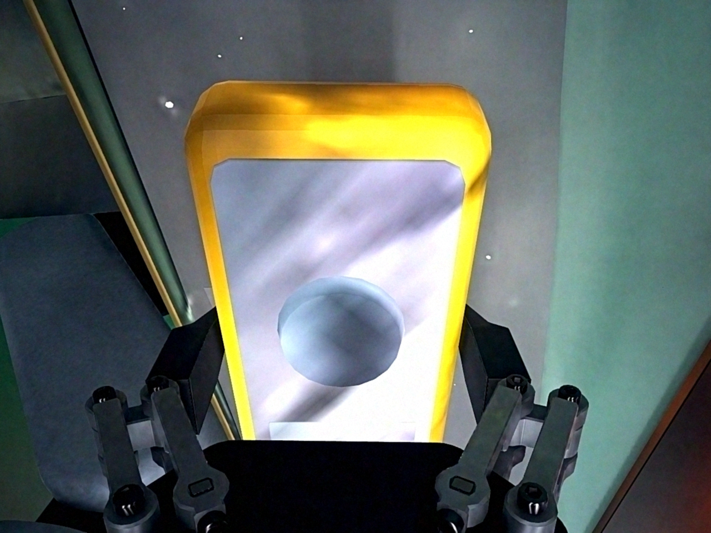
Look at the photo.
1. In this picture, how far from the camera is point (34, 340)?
about 565 mm
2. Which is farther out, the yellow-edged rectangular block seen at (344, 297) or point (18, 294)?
point (18, 294)
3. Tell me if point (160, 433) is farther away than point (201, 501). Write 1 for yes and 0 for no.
1
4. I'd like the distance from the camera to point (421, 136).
about 146 mm
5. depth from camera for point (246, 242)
about 163 mm
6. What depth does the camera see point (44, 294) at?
about 628 mm
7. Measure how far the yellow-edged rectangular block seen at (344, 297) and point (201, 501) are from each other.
about 72 mm
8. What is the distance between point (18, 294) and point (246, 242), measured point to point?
about 582 mm
